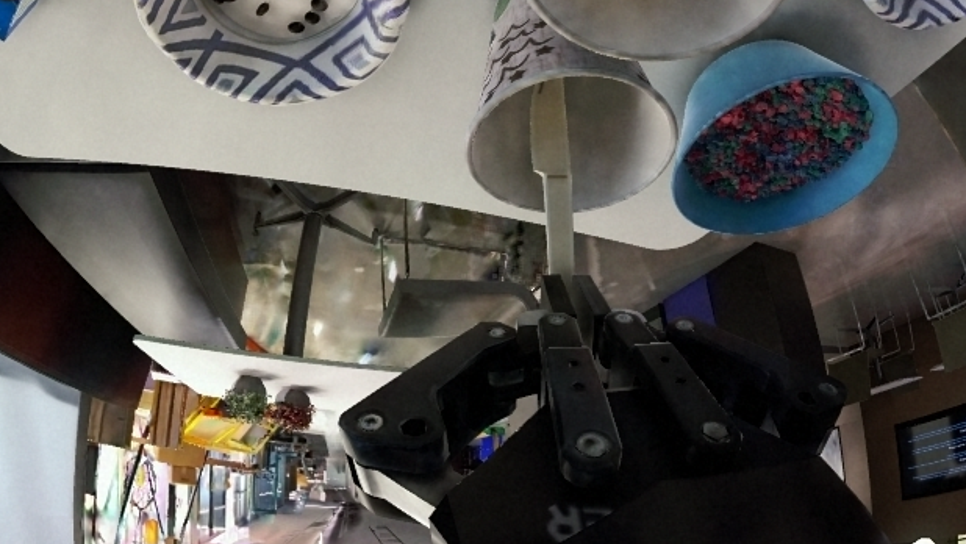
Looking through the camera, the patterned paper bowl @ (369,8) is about 19.6 cm away.
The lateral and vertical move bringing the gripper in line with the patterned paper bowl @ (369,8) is 9.1 cm left and 13.1 cm up.
